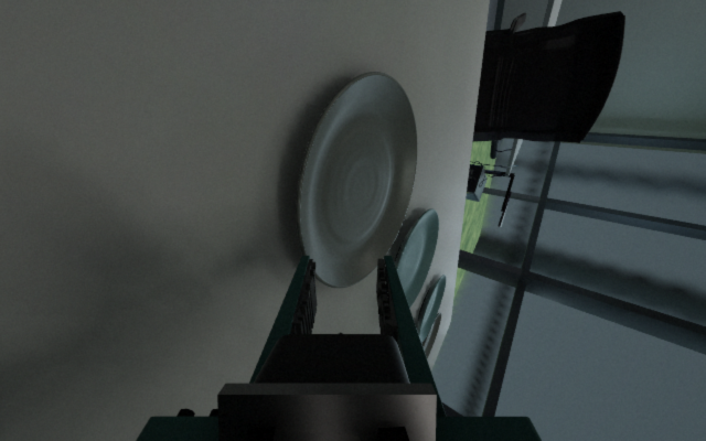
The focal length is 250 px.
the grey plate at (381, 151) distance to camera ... 9 in
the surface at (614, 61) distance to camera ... 36 in
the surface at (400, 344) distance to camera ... 3 in
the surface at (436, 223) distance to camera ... 17 in
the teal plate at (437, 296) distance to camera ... 28 in
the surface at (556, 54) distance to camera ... 41 in
